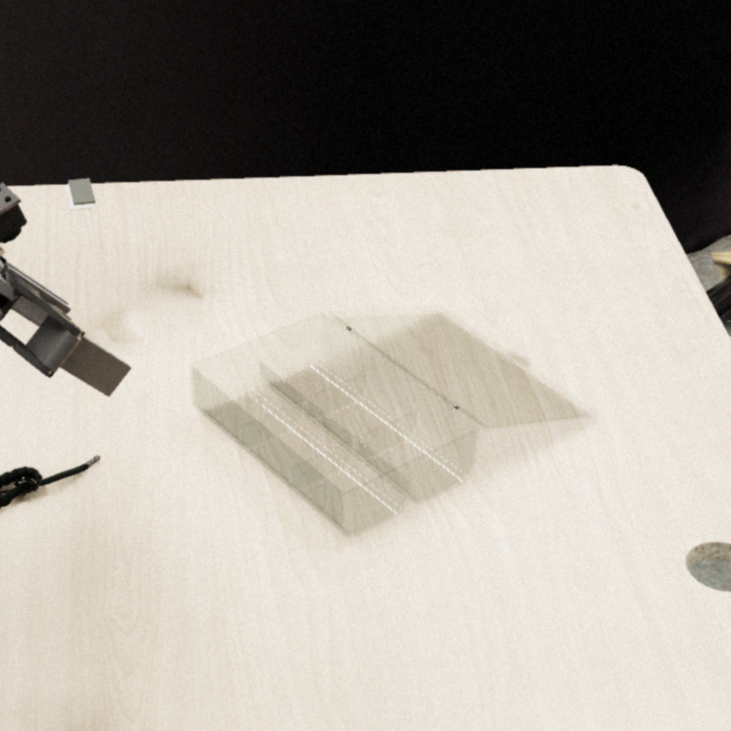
Prompt: What's the straight distance from the point at column 730, row 279 over to the point at column 428, row 611? I need it in feet. No need to be exact.
Response: 5 feet.

Prompt: whats closer to the camera the point at column 638, row 12 or the point at column 428, row 611
Response: The point at column 428, row 611.

Prompt: Compute the depth of the clear plastic organizer box near column 344, row 441 in camera coordinates. I need it in feet. No need to be exact.
Response: 4 feet.

Prompt: Which is closest to the camera between the point at column 334, row 571 and the point at column 268, row 239?
Response: The point at column 334, row 571.

Prompt: distance from camera to the point at column 730, row 279? I need it in feet. No need to be exact.
Response: 8 feet.

Prompt: how about the point at column 69, row 650, is it farther than 7 feet from the camera
Answer yes or no.
Response: No.

